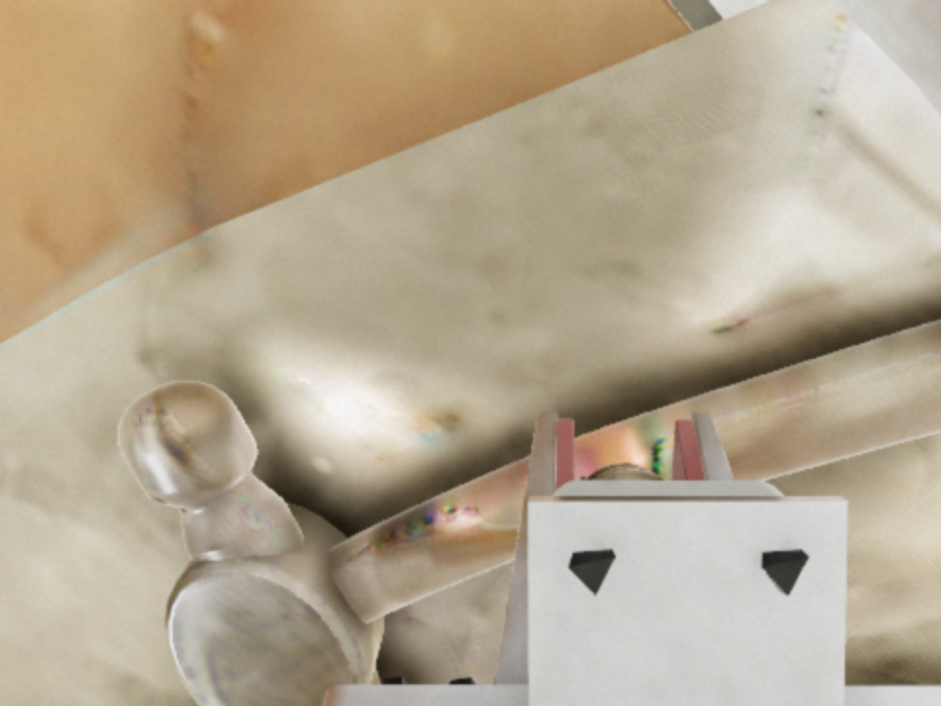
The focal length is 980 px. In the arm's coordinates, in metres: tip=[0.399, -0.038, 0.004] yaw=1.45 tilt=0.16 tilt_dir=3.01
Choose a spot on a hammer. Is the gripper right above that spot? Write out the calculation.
Hammer: pixel (291, 585)
Where the gripper would land: (607, 351)
Gap right in the image ≈ -0.076 m
Gap up in the image ≈ -0.047 m
Image right, in the arm's axes = (cos(yaw), sin(yaw)) = (cos(1.45), sin(1.45)) = (0.121, 0.993)
Image up, in the arm's axes = (-sin(yaw), cos(yaw)) = (-0.993, 0.121)
Move = gap right × image right + gap up × image up = -0.076 × (0.121, 0.993) + (-0.047) × (-0.993, 0.121) = (0.037, -0.081) m
New position = tip + move = (0.399, -0.038) + (0.037, -0.081) = (0.436, -0.119) m
Length of the move = √(0.037² + (-0.081)²) = 0.089 m
Lined up (within 0.02 m)? 0.089 ≥ 0.02, so no
